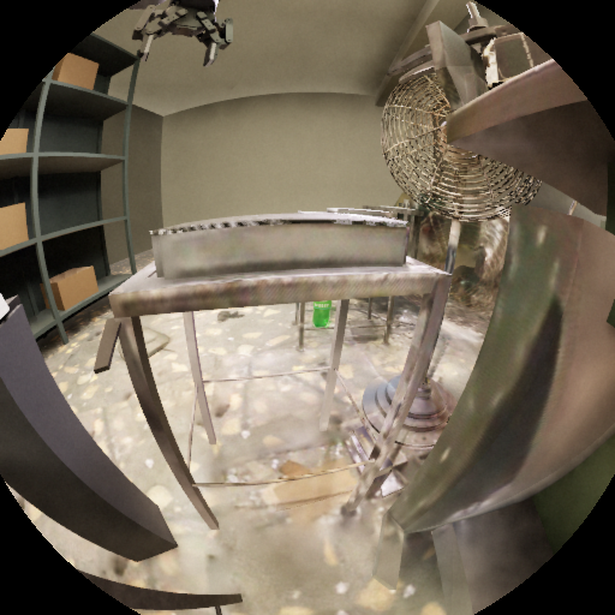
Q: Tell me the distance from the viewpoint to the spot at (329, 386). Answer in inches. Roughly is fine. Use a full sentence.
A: The spot at (329, 386) appears at a camera distance of 26 inches.
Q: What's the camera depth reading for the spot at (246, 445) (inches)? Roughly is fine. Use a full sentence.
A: From the viewpoint of this photo, the spot at (246, 445) is 26 inches away.
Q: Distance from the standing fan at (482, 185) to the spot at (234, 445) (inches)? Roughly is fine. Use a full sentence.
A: The distance separating the spot at (234, 445) and the standing fan at (482, 185) is roughly 42 inches.
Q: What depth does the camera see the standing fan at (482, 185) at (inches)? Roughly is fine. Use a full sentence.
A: The depth at the standing fan at (482, 185) is 19 inches.
